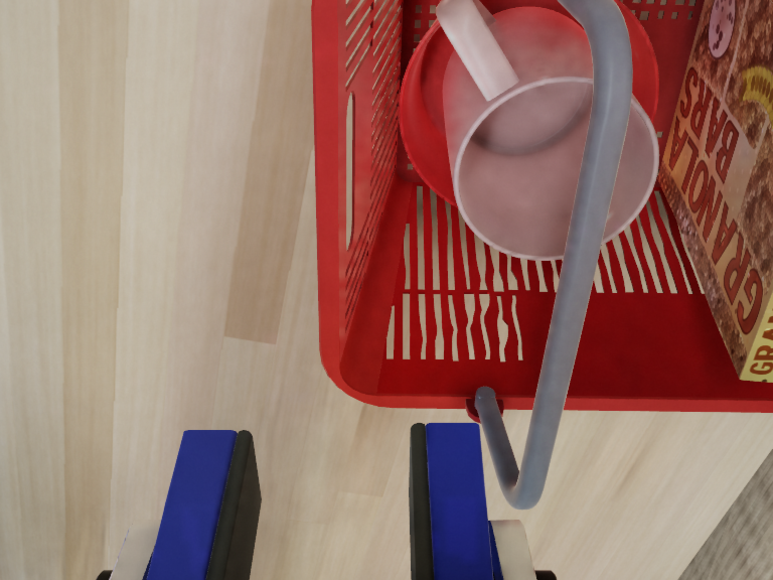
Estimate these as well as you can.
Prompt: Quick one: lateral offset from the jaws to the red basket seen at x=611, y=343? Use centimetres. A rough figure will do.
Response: Right by 11 centimetres

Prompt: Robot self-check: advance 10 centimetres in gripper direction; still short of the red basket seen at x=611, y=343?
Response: Yes

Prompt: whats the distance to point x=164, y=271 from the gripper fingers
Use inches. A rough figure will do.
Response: 14 inches

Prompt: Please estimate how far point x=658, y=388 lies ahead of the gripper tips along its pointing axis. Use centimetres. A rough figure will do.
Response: 16 centimetres

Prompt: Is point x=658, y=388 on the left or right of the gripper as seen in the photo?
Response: Right

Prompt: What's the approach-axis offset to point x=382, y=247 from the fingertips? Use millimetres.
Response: 236 millimetres

